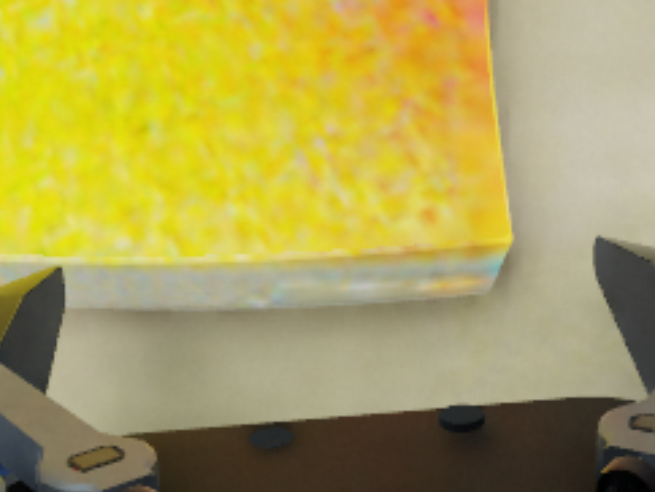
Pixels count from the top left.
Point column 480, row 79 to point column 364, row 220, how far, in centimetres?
3.9 cm
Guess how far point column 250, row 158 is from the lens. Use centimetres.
26.9 cm
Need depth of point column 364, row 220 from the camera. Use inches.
10.3 in
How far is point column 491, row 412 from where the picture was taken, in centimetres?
14.7 cm
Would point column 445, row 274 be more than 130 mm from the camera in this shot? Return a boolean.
true
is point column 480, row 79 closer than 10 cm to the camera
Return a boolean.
false
